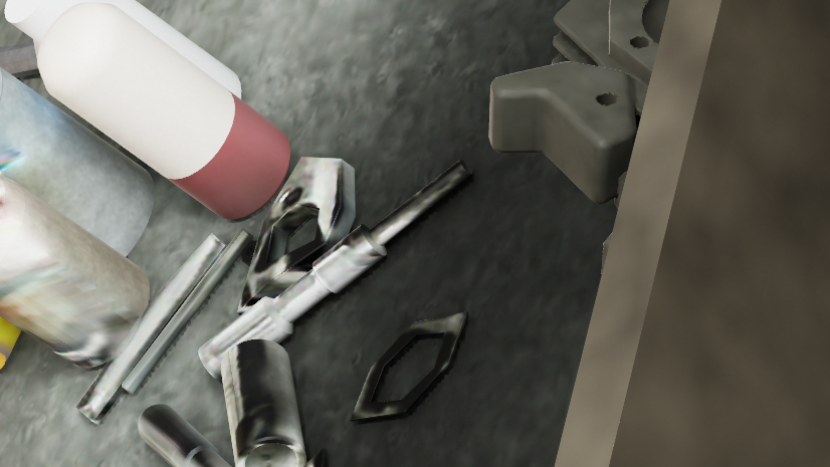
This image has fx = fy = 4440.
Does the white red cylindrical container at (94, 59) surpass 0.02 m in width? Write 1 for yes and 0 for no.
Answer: 1
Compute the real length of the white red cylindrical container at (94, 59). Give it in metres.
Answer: 0.13
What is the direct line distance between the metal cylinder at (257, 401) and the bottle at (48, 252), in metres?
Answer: 0.15
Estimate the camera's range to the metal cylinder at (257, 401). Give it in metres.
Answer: 1.87
